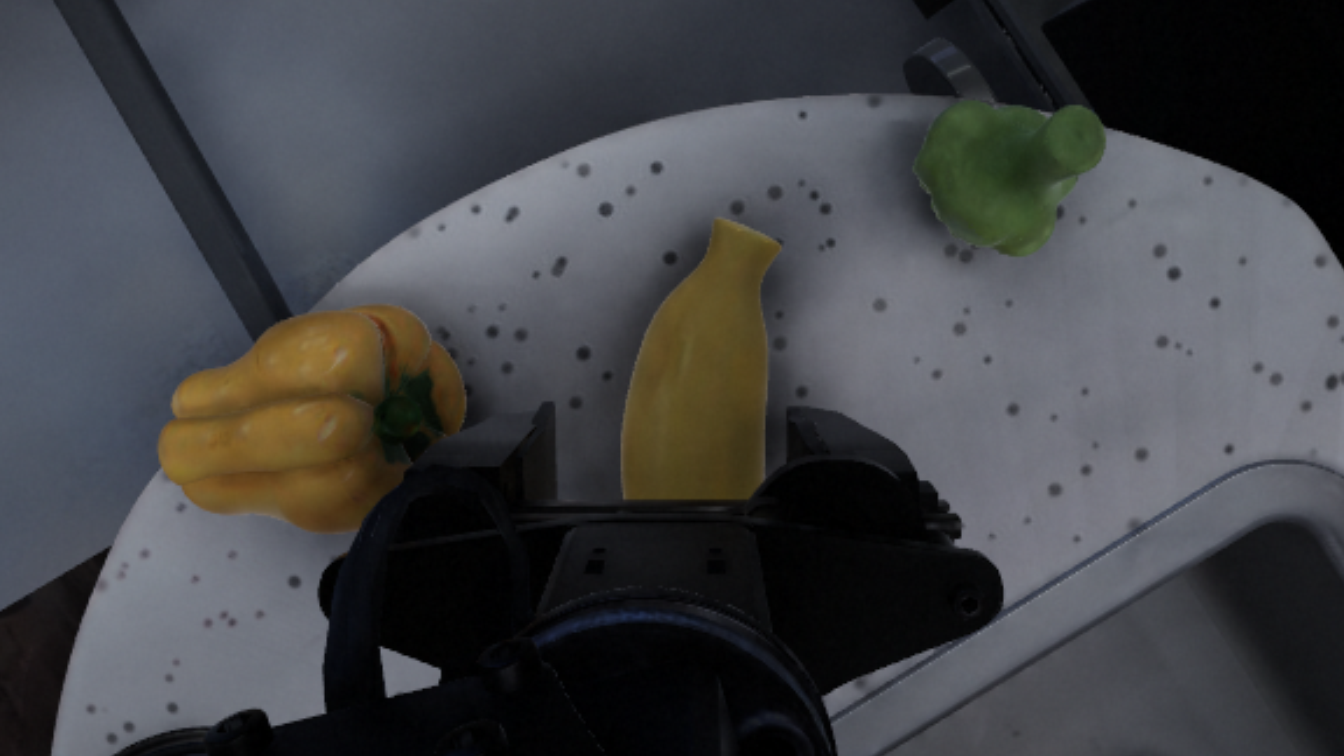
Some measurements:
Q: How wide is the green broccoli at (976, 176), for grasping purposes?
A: Looks like 3.4 cm.
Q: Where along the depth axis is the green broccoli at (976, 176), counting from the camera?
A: 18.8 cm, roughly.
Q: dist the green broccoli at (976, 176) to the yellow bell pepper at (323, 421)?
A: Around 14.2 cm, point to point.
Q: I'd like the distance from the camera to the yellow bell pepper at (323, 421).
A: Around 17.0 cm.
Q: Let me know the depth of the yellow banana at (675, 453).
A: It's about 18.8 cm away.
